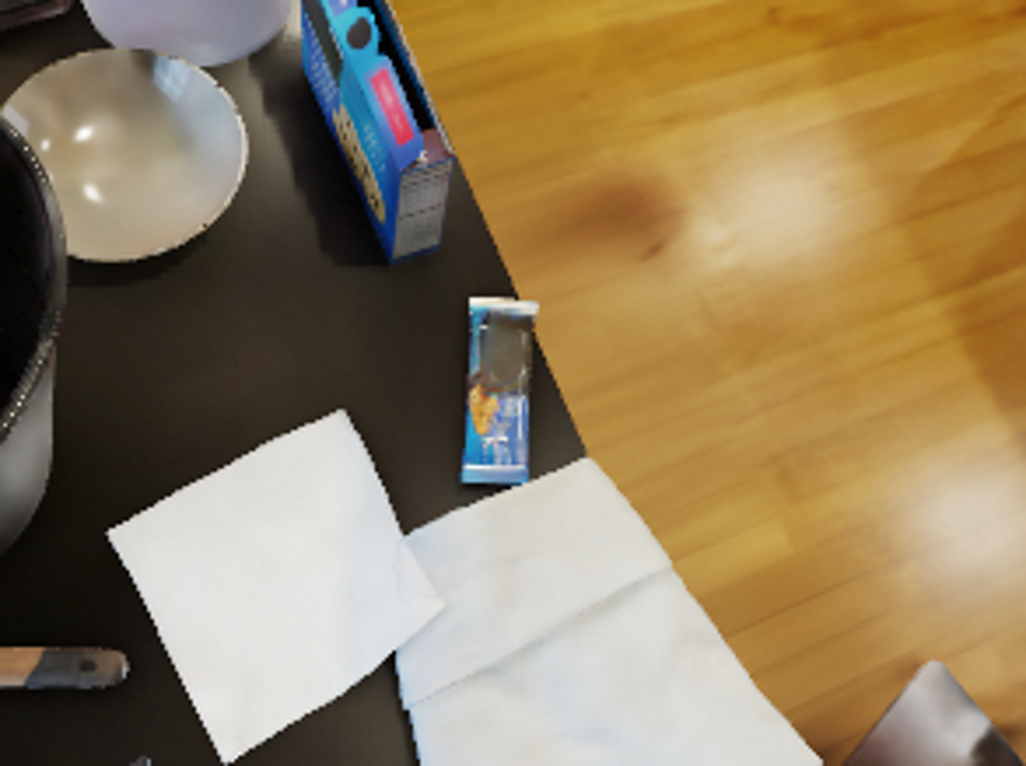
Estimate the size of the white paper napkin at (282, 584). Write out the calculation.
Real size ≈ 15.9 cm
Edges: (164, 645), (398, 525)
Size in pixels = sqrt((398 - 164)^2 + (645 - 525)^2) = 263 px
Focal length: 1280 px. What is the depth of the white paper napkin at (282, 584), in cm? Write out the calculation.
Distance from the camera = focal length * real size / size in pixels = 1280 * 15.9 / 263 = 77.4 cm
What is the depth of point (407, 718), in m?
0.807
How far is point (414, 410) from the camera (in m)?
0.897
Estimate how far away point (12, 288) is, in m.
0.759
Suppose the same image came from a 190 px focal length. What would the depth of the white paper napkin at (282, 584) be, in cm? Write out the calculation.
Distance from the camera = focal length * real size / size in pixels = 190 * 15.9 / 263 = 11.5 cm
